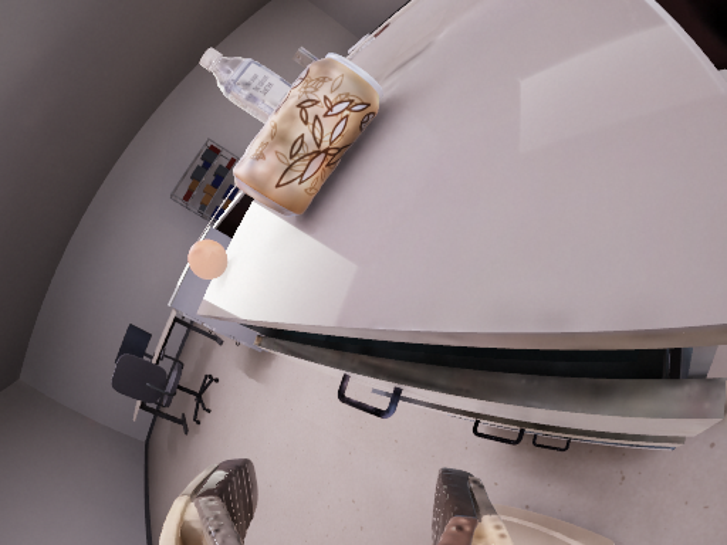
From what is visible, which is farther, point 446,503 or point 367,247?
point 367,247

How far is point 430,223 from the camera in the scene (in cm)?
11.1

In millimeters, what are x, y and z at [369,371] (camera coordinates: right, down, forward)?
(6, 85, 275)

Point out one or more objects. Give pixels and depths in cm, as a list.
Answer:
- gold drink can (308, 115): 19.3 cm
- clear plastic bottle (260, 84): 37.3 cm
- orange (203, 259): 39.0 cm

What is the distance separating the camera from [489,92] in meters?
0.121

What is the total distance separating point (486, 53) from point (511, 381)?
187 mm

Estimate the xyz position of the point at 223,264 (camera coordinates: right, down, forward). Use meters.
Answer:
(-0.188, -0.010, 0.413)

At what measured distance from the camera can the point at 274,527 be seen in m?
1.346

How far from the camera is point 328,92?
191 mm

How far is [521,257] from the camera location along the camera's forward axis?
74 mm

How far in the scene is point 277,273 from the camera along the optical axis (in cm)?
22.1

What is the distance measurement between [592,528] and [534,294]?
0.905 metres

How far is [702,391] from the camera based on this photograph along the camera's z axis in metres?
0.083

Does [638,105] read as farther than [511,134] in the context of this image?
No

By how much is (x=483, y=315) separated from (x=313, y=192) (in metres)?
0.176

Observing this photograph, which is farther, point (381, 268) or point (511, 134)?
point (381, 268)

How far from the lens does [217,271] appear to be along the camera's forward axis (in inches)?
16.05

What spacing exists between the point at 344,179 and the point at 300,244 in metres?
0.052
